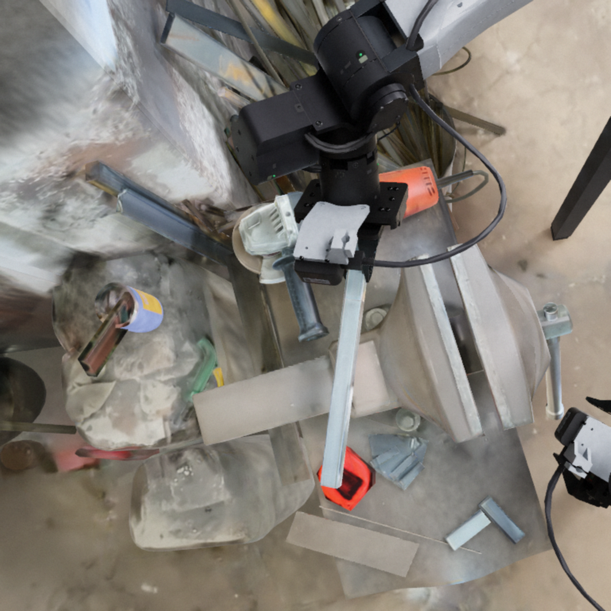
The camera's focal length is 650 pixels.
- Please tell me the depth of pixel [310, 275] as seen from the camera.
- 58.8 centimetres
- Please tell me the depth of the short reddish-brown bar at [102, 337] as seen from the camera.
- 102.2 centimetres
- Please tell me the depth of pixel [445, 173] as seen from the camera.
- 137.1 centimetres
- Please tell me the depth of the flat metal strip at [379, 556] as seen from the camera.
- 84.4 centimetres
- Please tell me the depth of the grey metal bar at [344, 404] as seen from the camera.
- 67.1 centimetres
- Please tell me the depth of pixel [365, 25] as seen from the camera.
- 49.2 centimetres
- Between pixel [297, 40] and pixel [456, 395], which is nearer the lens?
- pixel [456, 395]
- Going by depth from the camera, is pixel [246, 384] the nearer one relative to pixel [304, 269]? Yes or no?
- no
